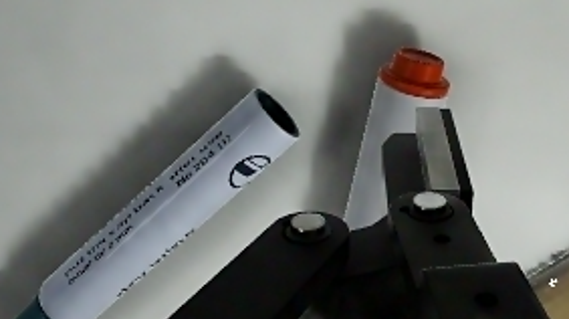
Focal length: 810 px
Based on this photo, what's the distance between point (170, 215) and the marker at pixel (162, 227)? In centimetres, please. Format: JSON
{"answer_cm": 0.4}
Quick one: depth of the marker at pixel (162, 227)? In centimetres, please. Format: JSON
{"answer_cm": 23.4}
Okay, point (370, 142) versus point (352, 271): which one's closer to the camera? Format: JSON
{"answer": "point (352, 271)"}
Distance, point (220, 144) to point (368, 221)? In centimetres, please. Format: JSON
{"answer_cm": 4.8}
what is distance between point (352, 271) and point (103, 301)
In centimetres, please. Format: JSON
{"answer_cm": 14.4}
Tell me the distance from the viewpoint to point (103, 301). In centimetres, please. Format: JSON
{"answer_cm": 24.6}
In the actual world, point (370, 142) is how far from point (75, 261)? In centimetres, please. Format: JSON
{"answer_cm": 9.3}
